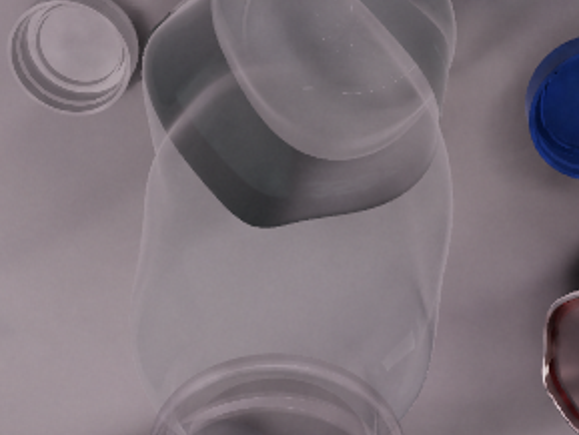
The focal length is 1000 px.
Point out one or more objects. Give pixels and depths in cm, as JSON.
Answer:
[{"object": "small clear bottle", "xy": [277, 327], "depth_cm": 12.6}, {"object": "white bottle cap", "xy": [57, 55], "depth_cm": 27.9}]

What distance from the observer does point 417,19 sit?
0.225 meters

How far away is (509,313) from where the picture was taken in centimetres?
31.3

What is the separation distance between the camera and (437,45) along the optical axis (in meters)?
0.224

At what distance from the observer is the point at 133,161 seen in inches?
11.64
